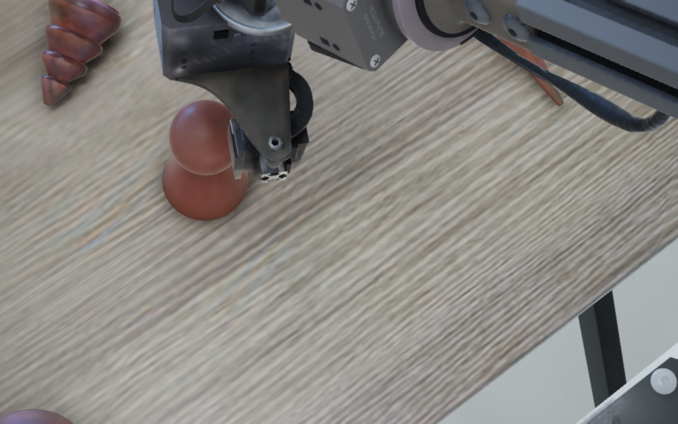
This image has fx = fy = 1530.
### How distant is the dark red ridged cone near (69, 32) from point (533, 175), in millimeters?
221

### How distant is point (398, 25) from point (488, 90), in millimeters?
310

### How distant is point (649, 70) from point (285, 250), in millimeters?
340

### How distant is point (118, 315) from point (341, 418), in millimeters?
108

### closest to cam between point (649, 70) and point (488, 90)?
point (649, 70)

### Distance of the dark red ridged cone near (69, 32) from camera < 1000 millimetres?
yes

